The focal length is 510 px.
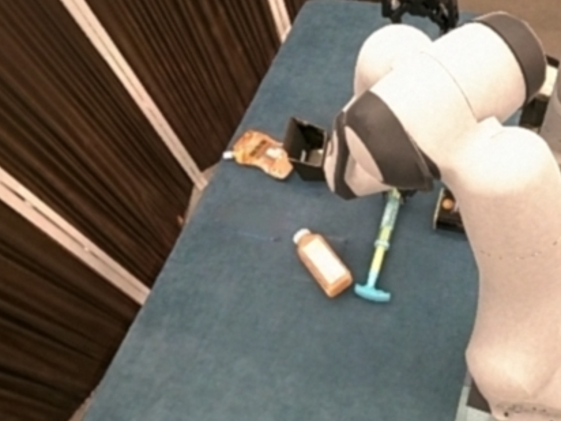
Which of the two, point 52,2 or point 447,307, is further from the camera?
point 52,2

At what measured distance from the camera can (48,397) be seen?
5.601 ft

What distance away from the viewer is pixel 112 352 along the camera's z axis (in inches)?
72.36

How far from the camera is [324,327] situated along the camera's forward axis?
1.063 m

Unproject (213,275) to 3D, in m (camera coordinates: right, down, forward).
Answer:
(-0.144, 0.149, 1.199)

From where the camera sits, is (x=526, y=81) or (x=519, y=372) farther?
(x=519, y=372)

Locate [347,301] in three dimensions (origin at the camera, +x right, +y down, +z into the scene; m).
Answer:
(0.147, 0.195, 1.078)

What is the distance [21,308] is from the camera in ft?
4.873

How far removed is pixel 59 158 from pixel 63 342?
0.562 metres

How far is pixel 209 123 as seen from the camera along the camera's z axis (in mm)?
2071

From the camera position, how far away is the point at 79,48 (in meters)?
1.579

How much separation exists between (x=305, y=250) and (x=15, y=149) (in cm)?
75.3

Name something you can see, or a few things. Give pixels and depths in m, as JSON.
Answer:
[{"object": "orange bottle", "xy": [316, 252], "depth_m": 1.089}, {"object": "yellow cyan tube", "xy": [391, 211], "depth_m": 1.127}, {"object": "orange spout pouch", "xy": [248, 150], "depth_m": 1.337}, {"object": "black open box", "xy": [302, 136], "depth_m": 1.272}]

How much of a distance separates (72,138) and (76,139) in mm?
15

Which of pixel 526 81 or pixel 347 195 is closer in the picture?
pixel 526 81

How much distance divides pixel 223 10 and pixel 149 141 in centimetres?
52.4

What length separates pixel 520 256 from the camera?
47.7cm

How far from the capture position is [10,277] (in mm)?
1418
